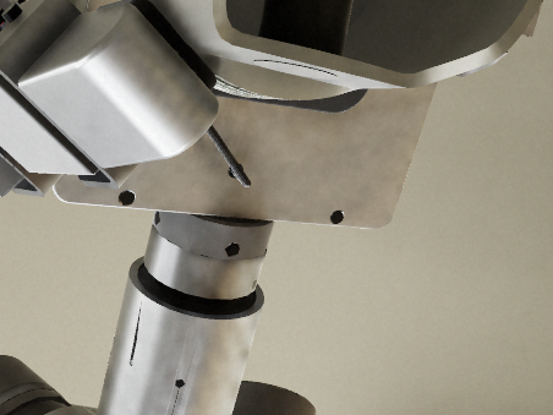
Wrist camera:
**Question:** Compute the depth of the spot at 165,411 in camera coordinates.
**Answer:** 326 millimetres

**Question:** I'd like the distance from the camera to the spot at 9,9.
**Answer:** 182 millimetres

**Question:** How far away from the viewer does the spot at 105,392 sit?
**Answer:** 341 millimetres

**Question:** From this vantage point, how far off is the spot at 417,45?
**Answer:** 178 millimetres

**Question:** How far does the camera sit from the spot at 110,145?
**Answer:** 171 millimetres

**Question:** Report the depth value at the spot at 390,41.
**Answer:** 186 millimetres

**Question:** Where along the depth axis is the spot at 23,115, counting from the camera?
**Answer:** 182 millimetres

